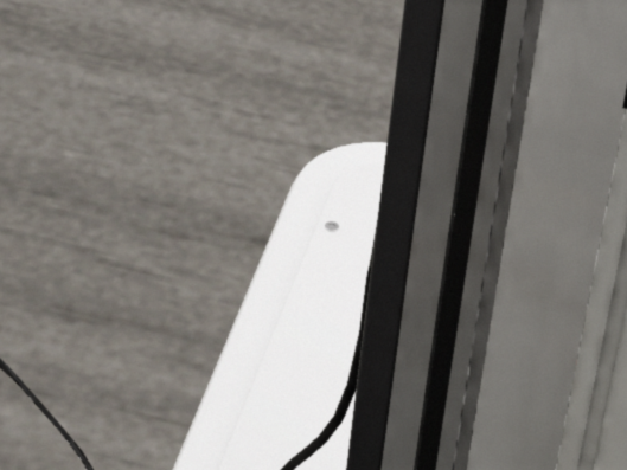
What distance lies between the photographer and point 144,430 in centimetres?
240.1

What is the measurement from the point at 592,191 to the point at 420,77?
7.0 centimetres

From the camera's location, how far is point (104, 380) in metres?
2.438

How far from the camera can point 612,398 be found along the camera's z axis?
95.5cm

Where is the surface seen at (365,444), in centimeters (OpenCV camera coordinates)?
(2.0, 8.0, 114.1)

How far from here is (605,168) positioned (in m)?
1.017

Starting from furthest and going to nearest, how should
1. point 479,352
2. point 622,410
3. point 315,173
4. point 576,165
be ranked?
1. point 315,173
2. point 479,352
3. point 576,165
4. point 622,410

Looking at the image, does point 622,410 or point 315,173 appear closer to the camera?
point 622,410

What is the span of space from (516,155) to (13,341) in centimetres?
146.5

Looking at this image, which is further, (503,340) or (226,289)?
(226,289)

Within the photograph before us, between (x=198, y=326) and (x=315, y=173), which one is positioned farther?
(x=198, y=326)

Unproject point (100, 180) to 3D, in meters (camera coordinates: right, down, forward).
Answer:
(-0.186, -0.048, 2.623)

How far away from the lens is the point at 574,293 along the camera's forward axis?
1.057 meters

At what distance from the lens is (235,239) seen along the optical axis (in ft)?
8.482

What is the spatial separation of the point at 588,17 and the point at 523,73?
4.1cm

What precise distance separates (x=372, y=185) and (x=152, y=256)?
84.3cm

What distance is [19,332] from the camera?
246.9 cm

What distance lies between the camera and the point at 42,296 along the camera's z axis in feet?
8.216

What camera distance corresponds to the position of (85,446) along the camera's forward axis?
2380 mm

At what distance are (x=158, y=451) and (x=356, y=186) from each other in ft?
2.294

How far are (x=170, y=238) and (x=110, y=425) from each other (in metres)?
0.234

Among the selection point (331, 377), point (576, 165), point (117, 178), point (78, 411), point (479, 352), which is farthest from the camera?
point (117, 178)

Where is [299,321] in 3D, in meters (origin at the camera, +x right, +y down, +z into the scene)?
(-0.008, 0.047, 1.646)
